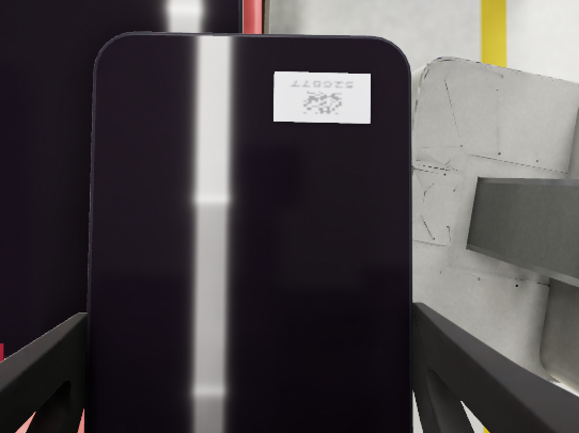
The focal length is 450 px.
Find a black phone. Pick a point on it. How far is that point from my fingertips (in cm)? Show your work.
Where the fingertips would meet: at (251, 327), depth ≈ 11.1 cm
Black phone: at (212, 339), depth ≈ 10.4 cm
Forward = object depth - fingertip depth = 10.4 - 11.1 = -0.7 cm
Right of the fingertips ≈ -0.9 cm
Down from the fingertips ≈ 0.1 cm
Straight-line distance = √(forward² + right² + down²) = √((-0.7)² + (-0.9)² + 0.1²) = 1.1 cm
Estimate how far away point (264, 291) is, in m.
0.105
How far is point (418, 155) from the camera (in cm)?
74.3
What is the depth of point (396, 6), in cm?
100.1
